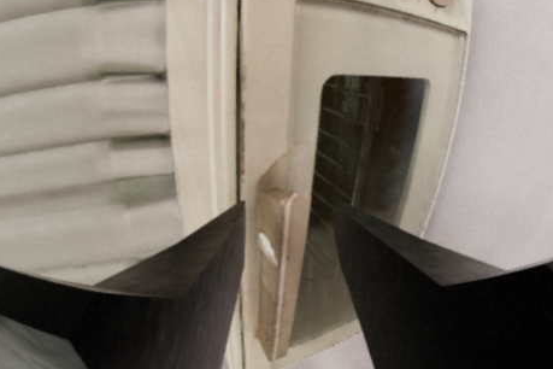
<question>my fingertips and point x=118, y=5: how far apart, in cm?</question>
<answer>36.3 centimeters</answer>
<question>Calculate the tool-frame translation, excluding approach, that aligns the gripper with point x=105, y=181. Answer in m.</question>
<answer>left by 0.244 meters and down by 0.107 meters</answer>
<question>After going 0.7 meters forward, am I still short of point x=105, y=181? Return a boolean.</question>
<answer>false</answer>
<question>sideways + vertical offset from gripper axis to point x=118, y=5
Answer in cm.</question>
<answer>left by 19.7 centimeters and up by 13.6 centimeters</answer>
